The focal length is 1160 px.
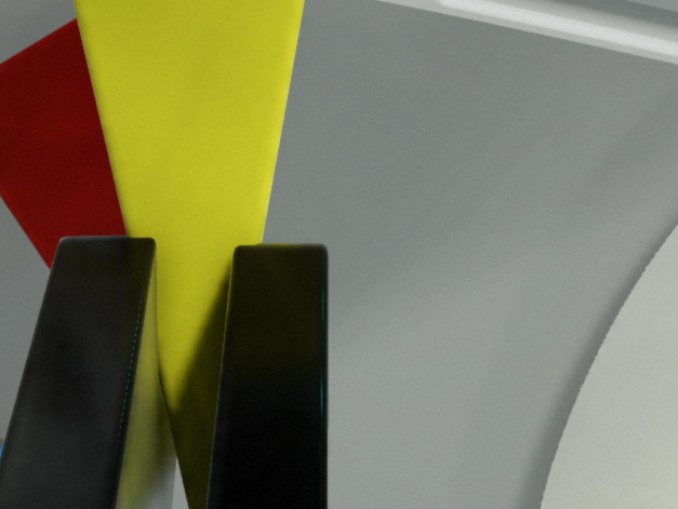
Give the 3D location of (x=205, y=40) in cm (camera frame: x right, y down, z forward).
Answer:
(-0.9, -1.5, 8.2)

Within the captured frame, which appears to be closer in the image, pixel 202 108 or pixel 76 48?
pixel 202 108

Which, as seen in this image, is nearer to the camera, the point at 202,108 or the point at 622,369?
the point at 202,108

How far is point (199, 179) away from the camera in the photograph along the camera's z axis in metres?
0.083

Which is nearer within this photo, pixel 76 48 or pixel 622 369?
pixel 76 48

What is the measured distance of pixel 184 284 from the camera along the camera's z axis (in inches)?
3.28

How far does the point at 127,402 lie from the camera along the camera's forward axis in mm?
70

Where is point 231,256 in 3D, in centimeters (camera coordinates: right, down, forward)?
(-0.8, 0.0, 8.3)

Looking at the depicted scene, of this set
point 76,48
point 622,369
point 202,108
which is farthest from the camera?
point 622,369

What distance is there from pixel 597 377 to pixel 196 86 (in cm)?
17.0

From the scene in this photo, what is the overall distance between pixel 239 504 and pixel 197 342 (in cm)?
2.1

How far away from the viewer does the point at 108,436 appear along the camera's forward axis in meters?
0.067

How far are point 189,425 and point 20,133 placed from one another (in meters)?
0.127

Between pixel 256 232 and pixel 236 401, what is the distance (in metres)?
0.017

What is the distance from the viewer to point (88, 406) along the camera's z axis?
6.9 centimetres

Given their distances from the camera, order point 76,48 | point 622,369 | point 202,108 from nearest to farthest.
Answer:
point 202,108
point 76,48
point 622,369

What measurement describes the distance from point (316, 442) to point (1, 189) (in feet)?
0.476

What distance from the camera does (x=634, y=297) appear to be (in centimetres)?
23.3

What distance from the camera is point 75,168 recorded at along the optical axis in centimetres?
20.0

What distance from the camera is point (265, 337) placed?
7.5 cm

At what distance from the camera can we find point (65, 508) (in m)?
0.063

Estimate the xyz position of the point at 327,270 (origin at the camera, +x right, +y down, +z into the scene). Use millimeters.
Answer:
(-1, 1, 81)
